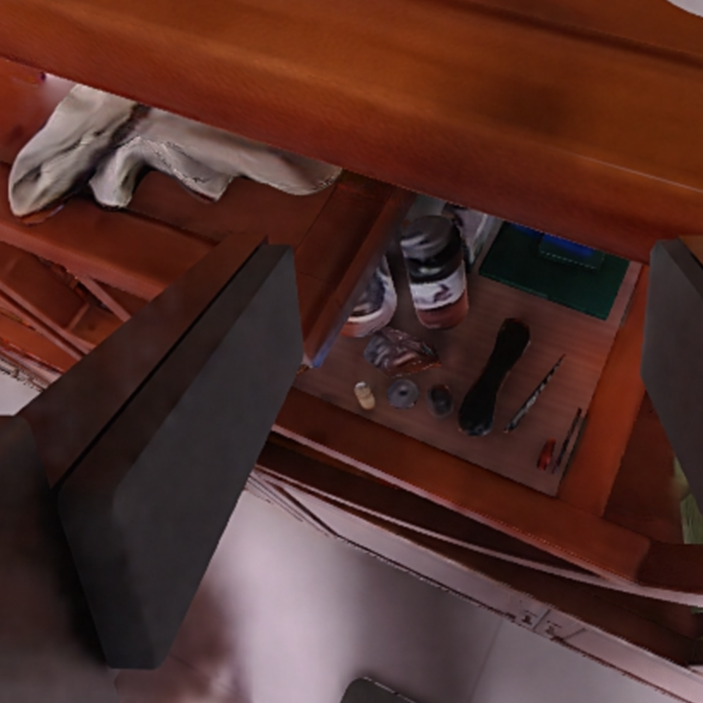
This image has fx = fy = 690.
<question>Depth estimate for the spot at column 602, row 490, please. Measure in cm.</question>
<answer>44.7cm</answer>
<question>What distance separates the flat green box at pixel column 502, row 262 from the camera, in cm?</question>
<answer>52.9cm</answer>
<question>If I'm looking through this camera, how far away is the spot at column 274, row 524, in cm?</question>
<answer>144.6cm</answer>
